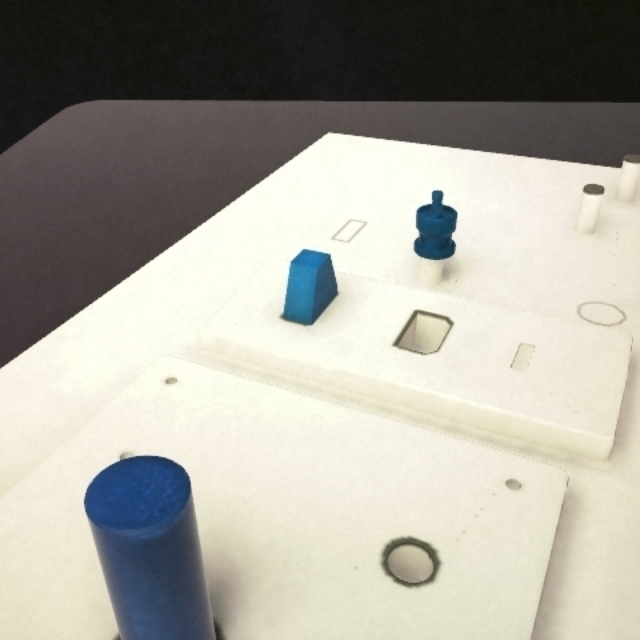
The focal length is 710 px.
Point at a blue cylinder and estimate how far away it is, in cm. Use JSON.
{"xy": [159, 546], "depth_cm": 10.0}
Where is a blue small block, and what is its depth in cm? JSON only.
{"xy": [307, 290], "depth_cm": 21.1}
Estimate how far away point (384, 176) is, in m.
0.34
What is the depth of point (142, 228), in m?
0.31
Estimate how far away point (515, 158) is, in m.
0.35
